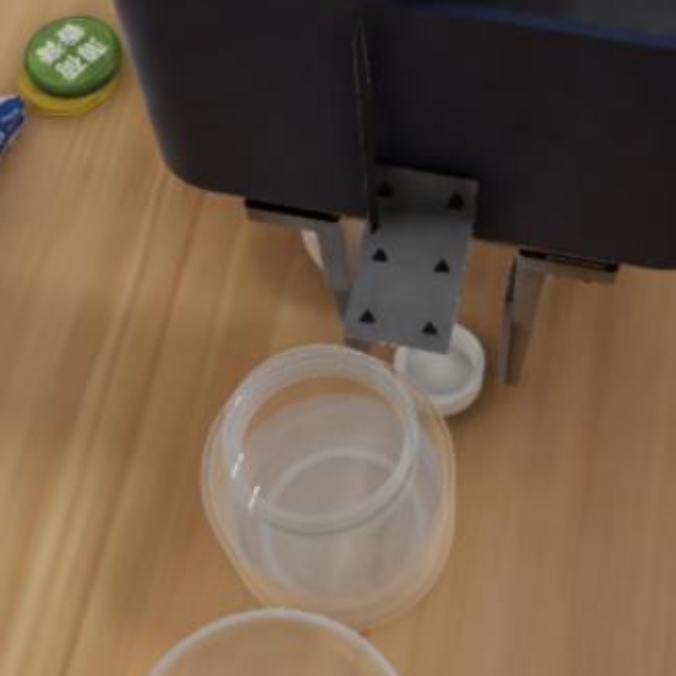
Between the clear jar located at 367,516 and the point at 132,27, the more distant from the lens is the clear jar located at 367,516.
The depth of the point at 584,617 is 40.8cm.
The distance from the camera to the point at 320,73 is 28.5cm.
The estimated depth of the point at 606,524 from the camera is 42.1cm.
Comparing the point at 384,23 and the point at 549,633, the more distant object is the point at 549,633.
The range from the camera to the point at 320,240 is 36.0cm.
